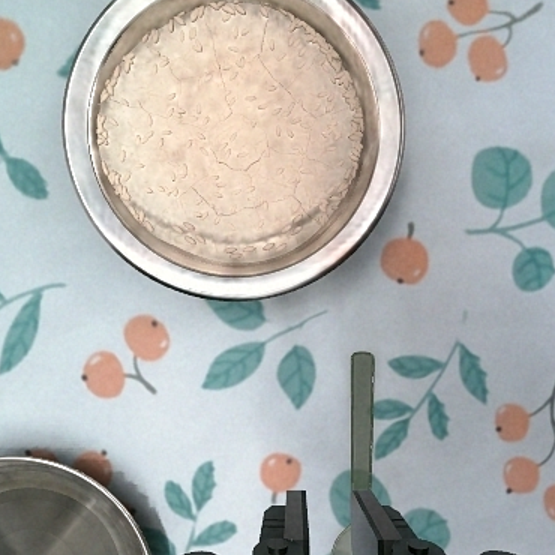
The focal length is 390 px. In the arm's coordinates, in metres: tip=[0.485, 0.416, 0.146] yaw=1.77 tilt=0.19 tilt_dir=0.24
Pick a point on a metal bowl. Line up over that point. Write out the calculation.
Metal bowl: at (374, 159)
Where the gripper would land: (312, 432)
Error right in the picture ≈ 0.021 m
Error up in the picture ≈ 0.128 m
Picture right, in the arm's axes = (cos(yaw), sin(yaw)) = (cos(1.77), sin(1.77)) = (-0.198, 0.980)
Picture up, in the arm's axes = (-sin(yaw), cos(yaw)) = (-0.980, -0.198)
Move = error right × picture right + error up × picture up = 0.021 × (-0.198, 0.980) + 0.128 × (-0.980, -0.198) = (-0.130, -0.005) m
Goal = tip + move = (0.485, 0.416) + (-0.130, -0.005) = (0.355, 0.411) m
Length of the move = √((-0.130)² + (-0.005)²) = 0.130 m
Lined up before moving (within 0.02 m)? 0.130 ≥ 0.02, so no
